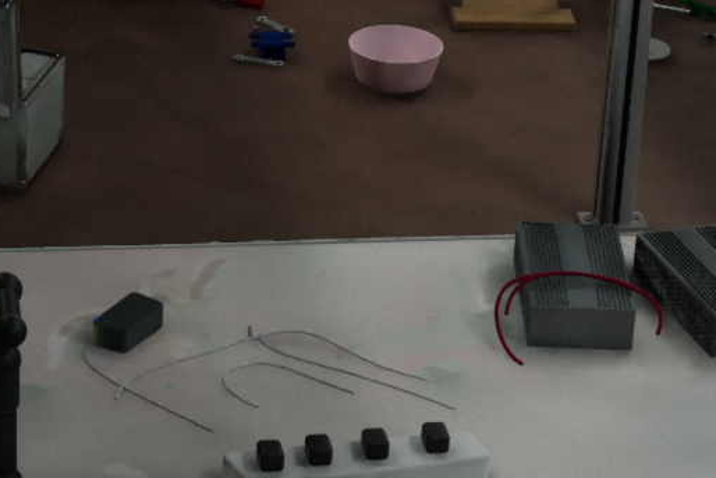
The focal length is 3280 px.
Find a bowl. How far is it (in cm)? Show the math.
Pixel: (389, 66)
Opposite edges: (352, 59), (438, 59)
Apparent span = 438 - 352 = 86 px
True span: about 10.8 cm
Depth = focal length * true span / apparent span = 3280 * 10.8 / 86 = 411.9 cm
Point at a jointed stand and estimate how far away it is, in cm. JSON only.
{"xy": [2, 460], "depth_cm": 313.2}
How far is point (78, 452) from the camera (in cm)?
330.1
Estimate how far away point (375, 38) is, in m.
4.192
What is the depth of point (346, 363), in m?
3.495
